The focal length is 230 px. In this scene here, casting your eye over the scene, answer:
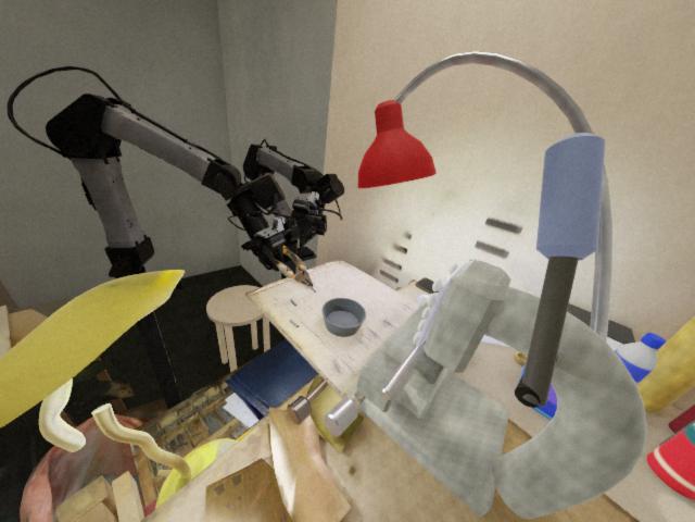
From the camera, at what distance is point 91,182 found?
0.484m

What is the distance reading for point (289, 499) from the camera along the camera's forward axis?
323 millimetres

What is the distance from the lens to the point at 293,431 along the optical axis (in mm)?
392

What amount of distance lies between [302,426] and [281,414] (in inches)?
1.67

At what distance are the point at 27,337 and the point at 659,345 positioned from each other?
0.894m

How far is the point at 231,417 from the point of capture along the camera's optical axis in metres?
0.631

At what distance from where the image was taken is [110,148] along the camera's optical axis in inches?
19.44

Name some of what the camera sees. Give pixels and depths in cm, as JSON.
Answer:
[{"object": "stool", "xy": [220, 308], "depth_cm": 111.1}, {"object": "dark grey bowl", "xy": [343, 311], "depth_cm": 51.9}]

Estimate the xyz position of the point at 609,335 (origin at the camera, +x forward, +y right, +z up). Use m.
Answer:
(0.525, 0.586, -0.166)

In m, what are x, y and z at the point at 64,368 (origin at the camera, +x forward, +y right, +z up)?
(0.169, -0.203, -0.077)

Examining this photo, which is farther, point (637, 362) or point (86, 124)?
point (637, 362)

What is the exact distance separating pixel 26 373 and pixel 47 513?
1.986 ft

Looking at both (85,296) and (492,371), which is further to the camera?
(492,371)

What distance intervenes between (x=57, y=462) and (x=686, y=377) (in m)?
1.353

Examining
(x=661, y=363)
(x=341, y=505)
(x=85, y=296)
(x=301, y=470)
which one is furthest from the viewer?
(x=661, y=363)

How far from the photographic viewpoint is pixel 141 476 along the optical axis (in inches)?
19.40

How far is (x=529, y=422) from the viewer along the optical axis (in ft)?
1.531

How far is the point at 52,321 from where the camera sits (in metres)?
0.198
